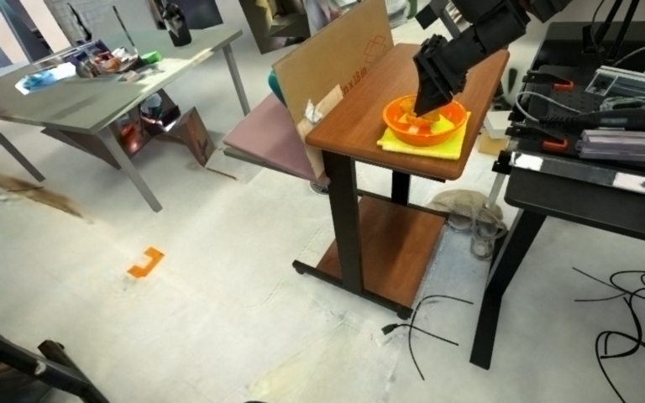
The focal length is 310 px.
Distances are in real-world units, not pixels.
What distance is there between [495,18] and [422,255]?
3.181 feet

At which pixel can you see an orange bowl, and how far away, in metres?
(423, 136), 0.580 metres

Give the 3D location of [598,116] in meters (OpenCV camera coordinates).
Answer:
(0.538, -0.166, 0.612)

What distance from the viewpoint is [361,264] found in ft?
3.528

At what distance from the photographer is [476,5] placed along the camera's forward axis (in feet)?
1.409

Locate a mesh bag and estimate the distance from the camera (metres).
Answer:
(453, 201), 1.493 metres

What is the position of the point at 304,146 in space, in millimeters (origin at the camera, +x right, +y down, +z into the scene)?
(-43, -130, 744)

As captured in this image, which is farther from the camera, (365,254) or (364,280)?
(365,254)

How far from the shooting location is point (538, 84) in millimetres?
827

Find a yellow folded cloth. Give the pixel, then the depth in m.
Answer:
[452,151], 0.596 m

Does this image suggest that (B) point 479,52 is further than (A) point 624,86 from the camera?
No

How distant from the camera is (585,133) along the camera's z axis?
0.582 m

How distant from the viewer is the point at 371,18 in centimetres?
94.2

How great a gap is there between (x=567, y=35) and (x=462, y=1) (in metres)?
1.476

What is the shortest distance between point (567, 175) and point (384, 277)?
2.513 ft

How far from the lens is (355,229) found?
0.924 meters

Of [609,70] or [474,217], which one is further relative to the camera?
[474,217]

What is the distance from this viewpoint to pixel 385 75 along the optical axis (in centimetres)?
89.5

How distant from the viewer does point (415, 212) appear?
4.736 ft

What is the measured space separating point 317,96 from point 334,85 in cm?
8.8
